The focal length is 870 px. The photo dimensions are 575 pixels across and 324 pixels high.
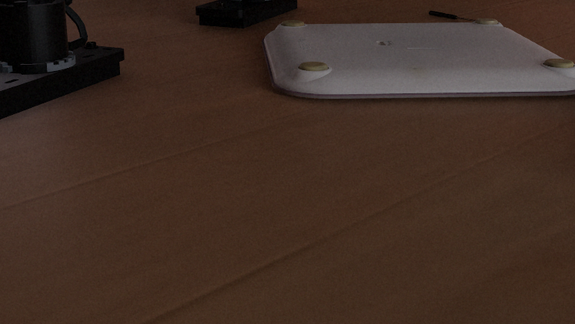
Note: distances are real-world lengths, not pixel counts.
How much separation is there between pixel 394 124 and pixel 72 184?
0.264 metres

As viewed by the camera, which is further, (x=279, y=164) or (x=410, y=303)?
(x=279, y=164)

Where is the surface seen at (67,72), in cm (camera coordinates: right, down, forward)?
(-19.6, -7.9, 76.4)

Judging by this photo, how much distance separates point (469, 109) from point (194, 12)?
0.580 meters

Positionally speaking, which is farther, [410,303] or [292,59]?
[292,59]

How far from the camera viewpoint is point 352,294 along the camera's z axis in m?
0.416

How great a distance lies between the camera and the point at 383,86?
76.0 cm

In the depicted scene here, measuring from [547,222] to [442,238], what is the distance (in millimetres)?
68

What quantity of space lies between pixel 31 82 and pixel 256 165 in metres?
0.242

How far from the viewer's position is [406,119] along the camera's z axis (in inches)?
27.62

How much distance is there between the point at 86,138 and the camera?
2.129 ft

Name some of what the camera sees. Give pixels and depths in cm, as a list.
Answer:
- white bathroom scale (315,65): 77.7 cm

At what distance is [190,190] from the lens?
0.546 meters

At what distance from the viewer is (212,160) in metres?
0.602

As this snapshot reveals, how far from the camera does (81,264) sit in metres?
0.443

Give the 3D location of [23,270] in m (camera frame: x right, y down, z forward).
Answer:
(-0.134, 0.055, 0.437)

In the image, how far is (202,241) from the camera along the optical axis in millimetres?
473

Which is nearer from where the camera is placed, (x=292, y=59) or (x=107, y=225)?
(x=107, y=225)
